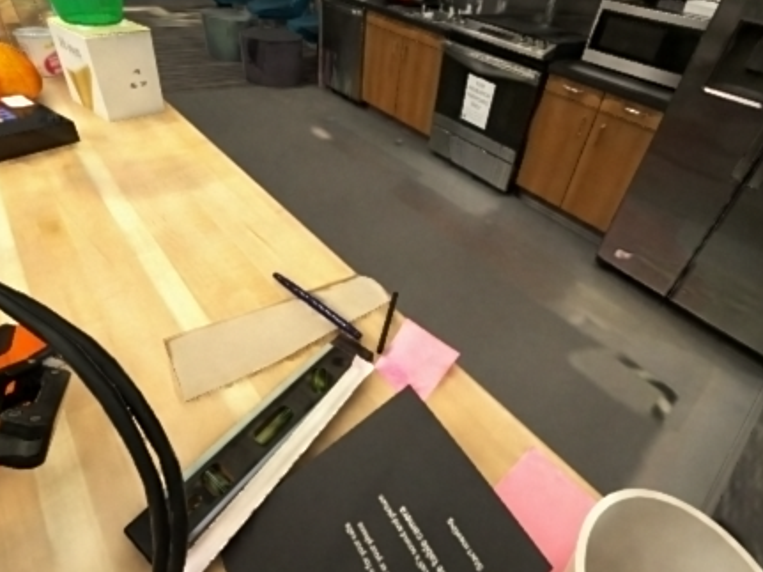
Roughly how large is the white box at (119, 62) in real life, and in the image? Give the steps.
Physical size ≈ 18.6 cm
Opposite edges: (64, 73), (153, 56)
Size in pixels = √((153 - 64)² + (73 - 56)²) = 91 px
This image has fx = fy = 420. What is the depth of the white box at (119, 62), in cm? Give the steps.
Depth = focal length × physical size / size in pixels = 420 × 18.6 / 91 = 85.8 cm
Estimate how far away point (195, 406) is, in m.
0.370
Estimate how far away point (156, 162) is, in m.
0.707
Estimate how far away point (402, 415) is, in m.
0.326
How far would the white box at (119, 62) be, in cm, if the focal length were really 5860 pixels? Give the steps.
Depth = focal length × physical size / size in pixels = 5860 × 18.6 / 91 = 1197.8 cm
